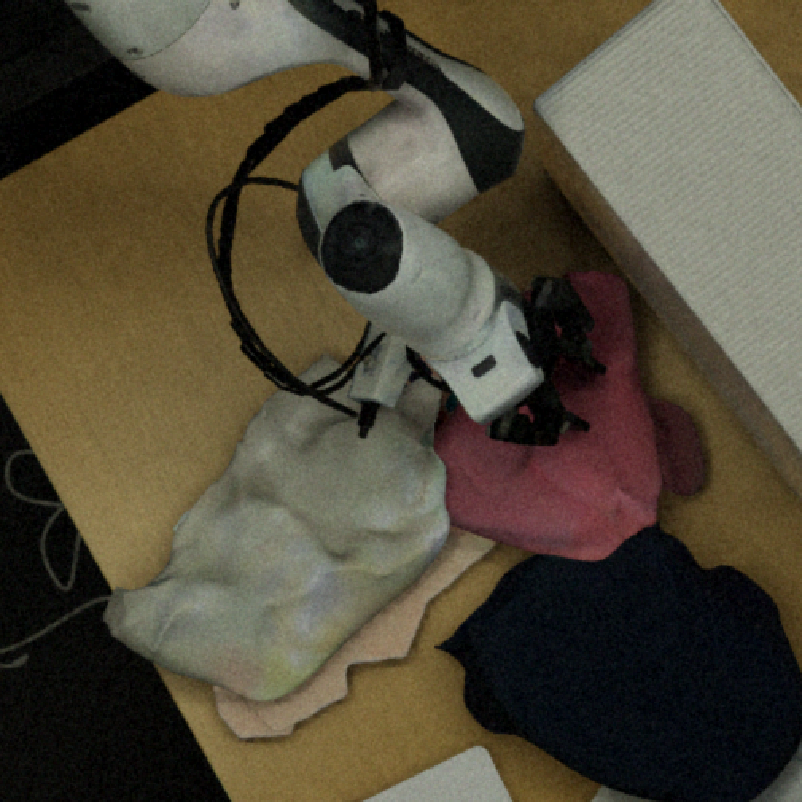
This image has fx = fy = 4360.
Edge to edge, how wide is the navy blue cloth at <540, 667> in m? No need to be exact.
0.2 metres.

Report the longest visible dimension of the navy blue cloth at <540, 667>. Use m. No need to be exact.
0.3 metres.

